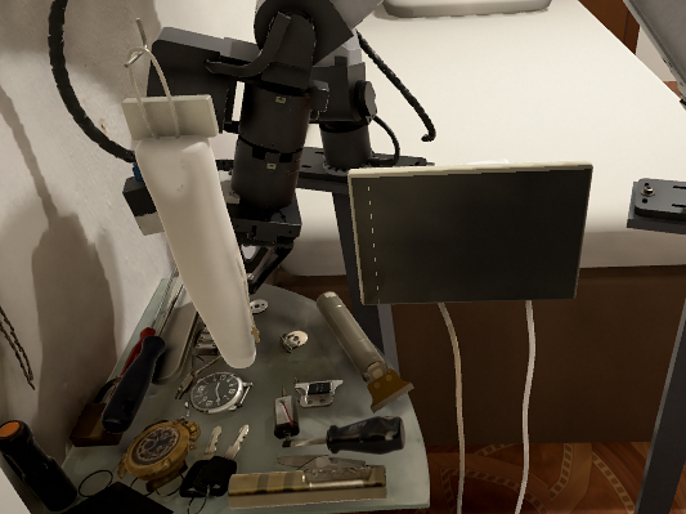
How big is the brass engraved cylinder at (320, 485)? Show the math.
True size: about 10.8 cm
Opposite edges: (227, 491), (385, 481)
Size in the image = sqrt((385 - 227)^2 + (491 - 481)^2) = 158 px
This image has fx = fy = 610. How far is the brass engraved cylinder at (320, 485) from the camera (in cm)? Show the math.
Depth = focal length * true size / size in the image = 610 * 10.8 / 158 = 41.7 cm
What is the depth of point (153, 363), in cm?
52.6
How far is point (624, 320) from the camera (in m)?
1.122
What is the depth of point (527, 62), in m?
1.737
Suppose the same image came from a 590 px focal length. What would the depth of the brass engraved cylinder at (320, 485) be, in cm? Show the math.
Depth = focal length * true size / size in the image = 590 * 10.8 / 158 = 40.3 cm
